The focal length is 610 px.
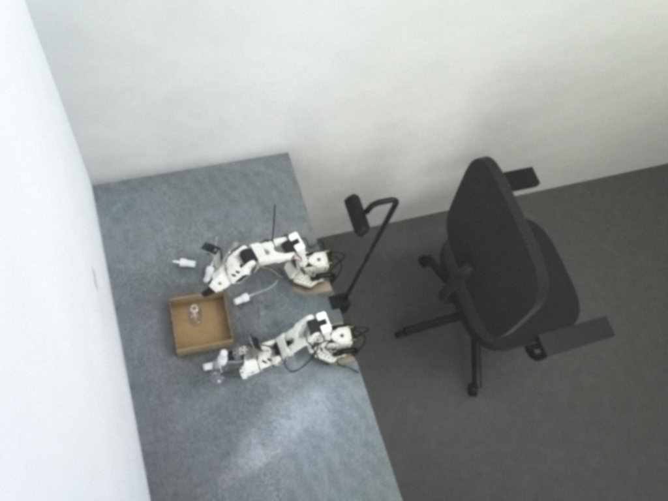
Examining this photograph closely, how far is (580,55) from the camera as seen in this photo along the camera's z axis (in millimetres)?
2010

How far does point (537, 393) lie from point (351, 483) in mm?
1277

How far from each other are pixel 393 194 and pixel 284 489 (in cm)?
134.4

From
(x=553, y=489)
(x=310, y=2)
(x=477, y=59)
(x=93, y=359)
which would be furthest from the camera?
(x=553, y=489)

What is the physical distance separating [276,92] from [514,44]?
28.95 inches

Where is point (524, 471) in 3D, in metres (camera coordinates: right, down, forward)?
(0.756, 0.878, 2.440)

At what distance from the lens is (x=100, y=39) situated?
1342 mm

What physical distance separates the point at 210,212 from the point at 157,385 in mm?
533

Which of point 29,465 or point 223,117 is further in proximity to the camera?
point 223,117

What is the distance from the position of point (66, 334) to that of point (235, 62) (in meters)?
0.920

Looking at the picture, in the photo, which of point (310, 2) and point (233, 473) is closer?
point (310, 2)

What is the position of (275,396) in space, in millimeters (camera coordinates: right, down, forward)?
(-158, 396, 1660)

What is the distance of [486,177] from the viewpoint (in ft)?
5.522

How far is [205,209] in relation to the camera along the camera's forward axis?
1.859m

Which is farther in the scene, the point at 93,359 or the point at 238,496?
the point at 238,496

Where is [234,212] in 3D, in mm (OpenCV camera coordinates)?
(-303, -114, 1871)

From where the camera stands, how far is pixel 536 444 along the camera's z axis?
2.494 m

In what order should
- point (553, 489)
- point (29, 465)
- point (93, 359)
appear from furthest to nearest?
point (553, 489) → point (93, 359) → point (29, 465)

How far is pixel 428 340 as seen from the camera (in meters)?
2.606

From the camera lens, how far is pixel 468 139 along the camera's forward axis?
230.3 centimetres

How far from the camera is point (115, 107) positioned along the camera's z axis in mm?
1556

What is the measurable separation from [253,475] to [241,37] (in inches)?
42.84

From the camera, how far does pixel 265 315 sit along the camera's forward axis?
175.1 centimetres
